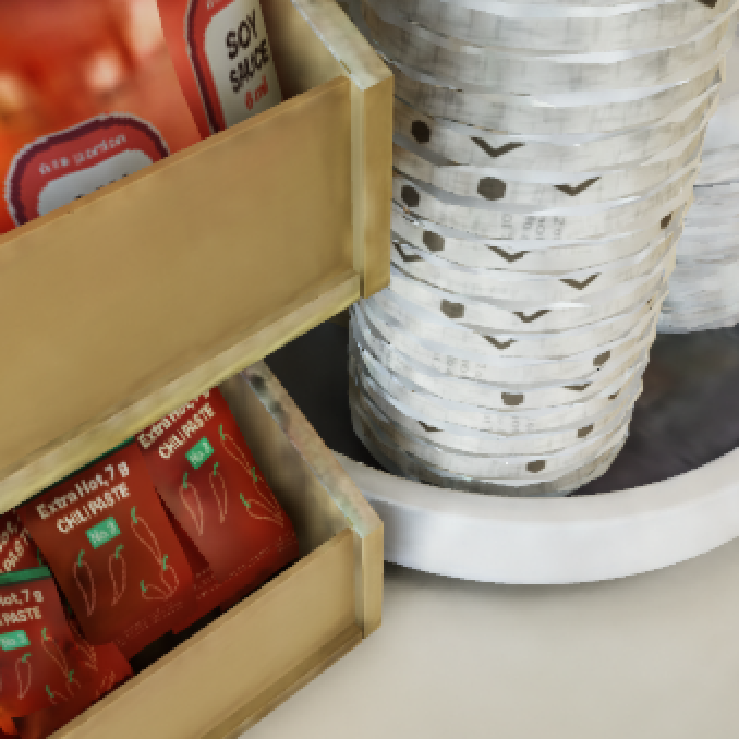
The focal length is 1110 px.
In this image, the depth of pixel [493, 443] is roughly 31.4 centimeters.
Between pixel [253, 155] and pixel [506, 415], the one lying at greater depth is pixel [506, 415].
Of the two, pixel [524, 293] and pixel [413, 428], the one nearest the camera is pixel [524, 293].
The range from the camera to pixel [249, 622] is 27.9 centimeters.
